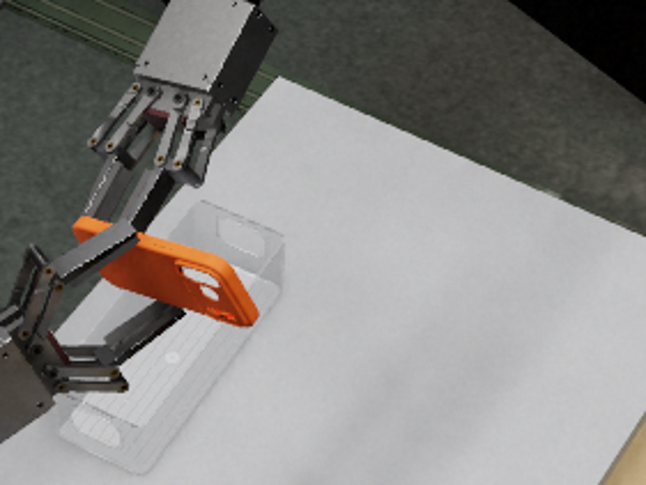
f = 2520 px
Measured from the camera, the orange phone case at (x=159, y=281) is 189 centimeters away.
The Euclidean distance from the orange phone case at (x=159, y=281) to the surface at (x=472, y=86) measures 162 centimeters.
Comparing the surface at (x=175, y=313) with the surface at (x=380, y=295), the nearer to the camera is the surface at (x=175, y=313).
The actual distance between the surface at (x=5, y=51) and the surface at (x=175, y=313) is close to 164 centimeters.
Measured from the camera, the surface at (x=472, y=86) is 346 centimeters away.
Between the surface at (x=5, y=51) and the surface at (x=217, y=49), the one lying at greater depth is the surface at (x=5, y=51).
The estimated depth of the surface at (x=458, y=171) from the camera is 246 centimeters.
